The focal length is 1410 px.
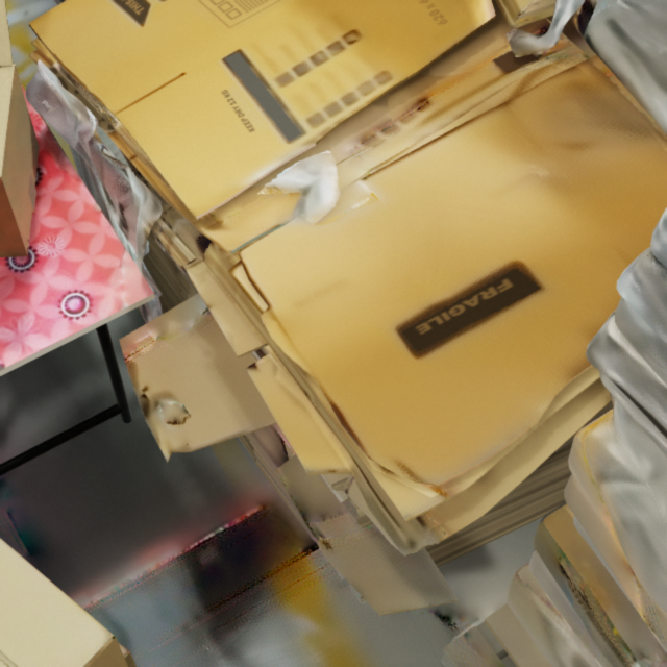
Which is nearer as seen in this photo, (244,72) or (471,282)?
(471,282)

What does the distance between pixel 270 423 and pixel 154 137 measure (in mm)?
559

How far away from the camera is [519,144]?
2471 millimetres

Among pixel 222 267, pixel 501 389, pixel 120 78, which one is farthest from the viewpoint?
pixel 120 78

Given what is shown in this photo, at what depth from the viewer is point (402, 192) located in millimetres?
2437

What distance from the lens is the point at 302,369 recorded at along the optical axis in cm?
233.0

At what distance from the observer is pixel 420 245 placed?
2393 millimetres

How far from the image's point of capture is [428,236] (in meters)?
2.400

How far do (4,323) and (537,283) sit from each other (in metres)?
0.981

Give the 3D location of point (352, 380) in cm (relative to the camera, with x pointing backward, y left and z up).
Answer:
(-229.4, -3.1, -7.7)

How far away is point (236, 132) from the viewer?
2.509 meters

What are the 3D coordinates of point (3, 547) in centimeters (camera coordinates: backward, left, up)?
(-212.2, 49.6, -32.2)

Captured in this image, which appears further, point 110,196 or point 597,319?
point 110,196

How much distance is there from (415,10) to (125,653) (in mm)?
1261

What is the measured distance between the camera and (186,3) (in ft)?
8.888

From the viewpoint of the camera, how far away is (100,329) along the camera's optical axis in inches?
116.10

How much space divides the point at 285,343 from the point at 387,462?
265 mm
